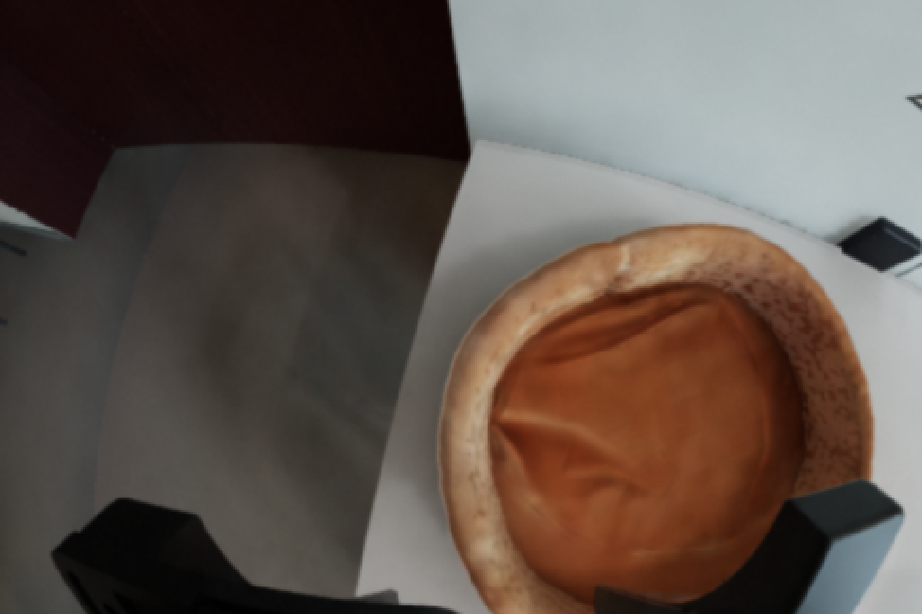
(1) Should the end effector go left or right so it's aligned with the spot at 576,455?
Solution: I'm going with right.
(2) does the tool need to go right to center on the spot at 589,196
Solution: yep
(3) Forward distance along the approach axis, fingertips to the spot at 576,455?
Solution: That'd be 9.0 cm.
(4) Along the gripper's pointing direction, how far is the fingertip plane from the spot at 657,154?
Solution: Around 15.4 cm forward.
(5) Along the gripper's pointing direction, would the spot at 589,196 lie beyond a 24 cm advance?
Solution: nope
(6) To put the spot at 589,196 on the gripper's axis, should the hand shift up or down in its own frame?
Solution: It's up in the gripper's frame.
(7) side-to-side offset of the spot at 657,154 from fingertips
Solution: Maybe 10.7 cm to the right.
